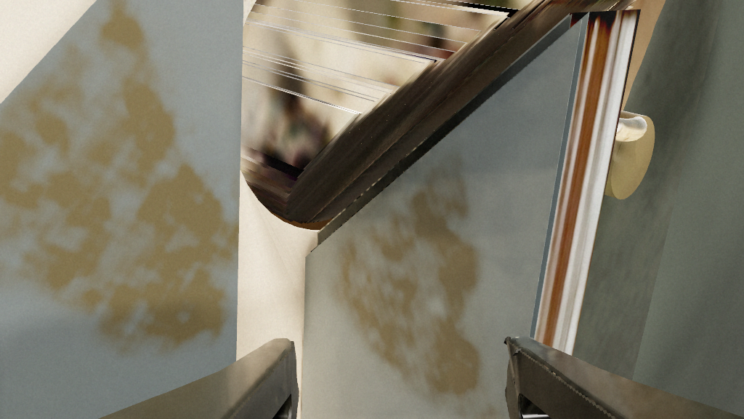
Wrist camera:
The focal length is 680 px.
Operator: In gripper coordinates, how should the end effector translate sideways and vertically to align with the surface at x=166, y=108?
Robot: left: 6.4 centimeters, up: 4.1 centimeters
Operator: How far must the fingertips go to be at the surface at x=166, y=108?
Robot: 10.0 centimeters
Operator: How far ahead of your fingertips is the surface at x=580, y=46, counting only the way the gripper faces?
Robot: 3.9 centimeters
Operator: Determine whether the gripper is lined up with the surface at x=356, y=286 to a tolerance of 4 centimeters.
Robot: yep
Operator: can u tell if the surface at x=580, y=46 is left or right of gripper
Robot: right
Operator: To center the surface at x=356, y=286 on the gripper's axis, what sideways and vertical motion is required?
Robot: left: 1.2 centimeters, down: 2.6 centimeters
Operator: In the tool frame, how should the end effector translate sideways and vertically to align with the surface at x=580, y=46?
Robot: right: 4.2 centimeters, up: 6.1 centimeters
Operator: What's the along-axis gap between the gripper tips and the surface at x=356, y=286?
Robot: 9.0 centimeters
